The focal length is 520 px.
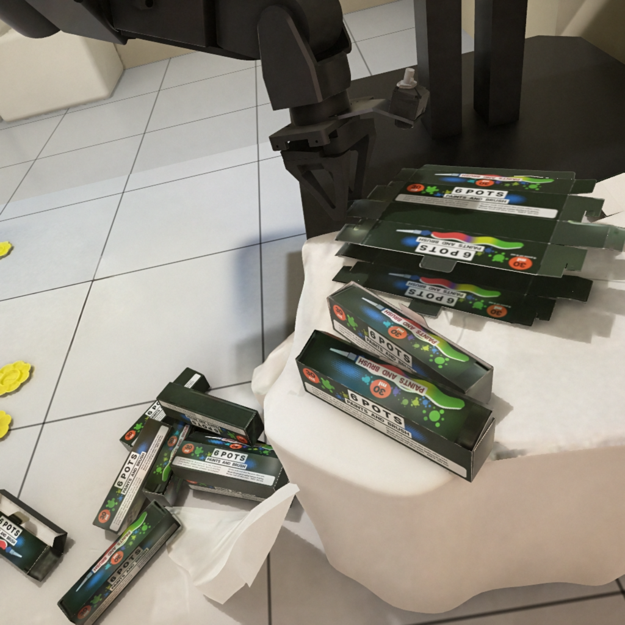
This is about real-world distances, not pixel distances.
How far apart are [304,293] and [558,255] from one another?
0.252m

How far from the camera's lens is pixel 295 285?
3.442ft

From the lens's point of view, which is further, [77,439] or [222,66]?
[222,66]

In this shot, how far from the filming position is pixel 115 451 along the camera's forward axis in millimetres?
842

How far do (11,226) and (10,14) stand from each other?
1.112m

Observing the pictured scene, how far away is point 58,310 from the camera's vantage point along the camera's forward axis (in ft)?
3.774

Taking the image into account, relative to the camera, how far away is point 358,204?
0.545m

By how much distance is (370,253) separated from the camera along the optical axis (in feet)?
1.905

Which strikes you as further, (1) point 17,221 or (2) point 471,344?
(1) point 17,221

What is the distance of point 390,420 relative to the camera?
1.286 feet

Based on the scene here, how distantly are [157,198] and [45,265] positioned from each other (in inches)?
13.28

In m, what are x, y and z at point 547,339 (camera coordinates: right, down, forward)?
(0.204, 0.024, 0.452)

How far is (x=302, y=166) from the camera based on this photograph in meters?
0.507

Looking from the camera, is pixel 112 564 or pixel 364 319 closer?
pixel 364 319

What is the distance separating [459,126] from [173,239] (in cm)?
72.3

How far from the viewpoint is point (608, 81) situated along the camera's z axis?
889mm

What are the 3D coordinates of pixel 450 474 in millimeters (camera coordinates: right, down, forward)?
(102, 120, 386)
